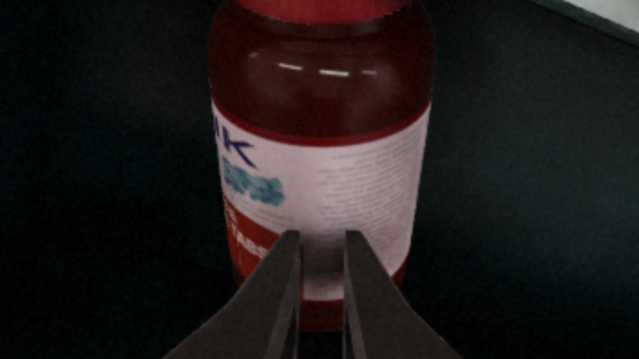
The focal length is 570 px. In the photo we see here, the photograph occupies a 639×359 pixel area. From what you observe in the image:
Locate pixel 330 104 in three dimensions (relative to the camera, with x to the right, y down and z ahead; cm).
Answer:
(0.2, -1.3, 9.4)

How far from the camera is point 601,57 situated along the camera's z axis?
5.20 inches

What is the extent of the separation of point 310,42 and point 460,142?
7.1 centimetres

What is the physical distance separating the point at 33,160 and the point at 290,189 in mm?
88

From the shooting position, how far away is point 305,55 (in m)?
0.092

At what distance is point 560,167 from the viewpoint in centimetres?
15.3

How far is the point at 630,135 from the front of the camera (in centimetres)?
14.5

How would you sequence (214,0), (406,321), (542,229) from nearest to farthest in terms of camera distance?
(406,321) → (214,0) → (542,229)

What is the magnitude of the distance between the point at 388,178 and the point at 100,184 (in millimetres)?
100

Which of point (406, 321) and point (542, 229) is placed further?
point (542, 229)

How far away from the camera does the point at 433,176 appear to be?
159 mm

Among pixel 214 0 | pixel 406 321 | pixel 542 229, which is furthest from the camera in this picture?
pixel 542 229

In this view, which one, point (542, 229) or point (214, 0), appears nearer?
point (214, 0)

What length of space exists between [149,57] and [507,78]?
0.089 m

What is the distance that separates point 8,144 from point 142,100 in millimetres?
33

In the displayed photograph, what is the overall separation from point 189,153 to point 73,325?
57 mm

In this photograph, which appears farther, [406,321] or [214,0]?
[214,0]

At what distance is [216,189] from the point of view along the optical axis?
16.9 centimetres

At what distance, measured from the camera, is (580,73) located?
135 millimetres

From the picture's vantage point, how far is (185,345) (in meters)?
0.071

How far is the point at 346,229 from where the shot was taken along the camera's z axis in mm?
113

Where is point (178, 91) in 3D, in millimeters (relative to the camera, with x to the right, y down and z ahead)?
(-37, -23, 148)

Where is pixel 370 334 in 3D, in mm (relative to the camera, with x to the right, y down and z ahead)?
(6, 19, 74)
